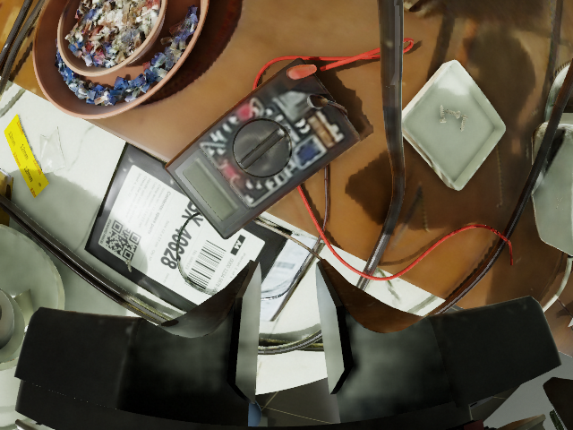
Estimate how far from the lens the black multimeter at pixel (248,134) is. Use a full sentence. Along the camera's viewing axis, the black multimeter at pixel (248,134) is 19.1 cm out.
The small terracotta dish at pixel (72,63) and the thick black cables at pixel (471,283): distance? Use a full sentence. The small terracotta dish at pixel (72,63) and the thick black cables at pixel (471,283) are 40.2 cm apart.
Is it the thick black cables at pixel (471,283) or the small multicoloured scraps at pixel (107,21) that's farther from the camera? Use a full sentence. Between the small multicoloured scraps at pixel (107,21) and the thick black cables at pixel (471,283), the one that lies farther from the camera is the thick black cables.
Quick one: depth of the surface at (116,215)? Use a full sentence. The surface at (116,215) lies at roughly 25.9 cm from the camera.
